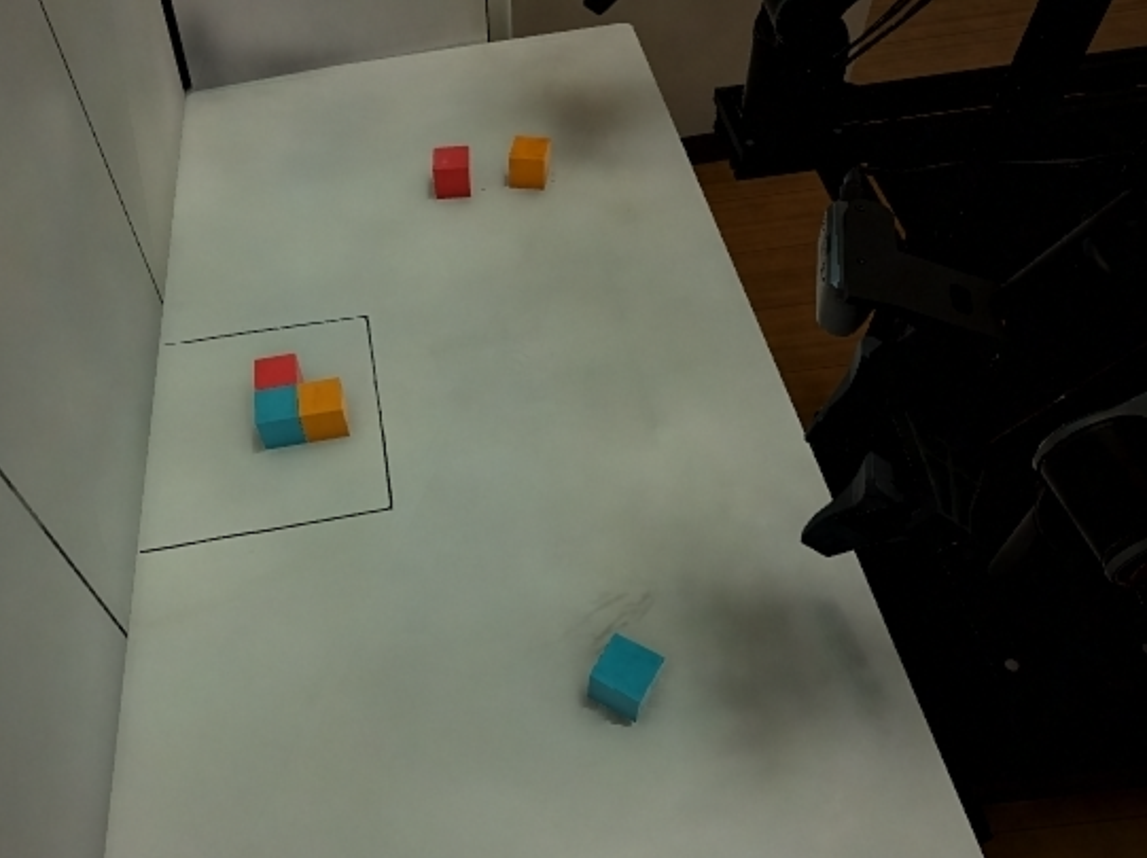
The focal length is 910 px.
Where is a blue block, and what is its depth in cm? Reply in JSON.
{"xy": [626, 672], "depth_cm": 65.1}
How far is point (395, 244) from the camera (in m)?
1.00
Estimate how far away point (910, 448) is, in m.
0.43
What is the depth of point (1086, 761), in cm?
110.1
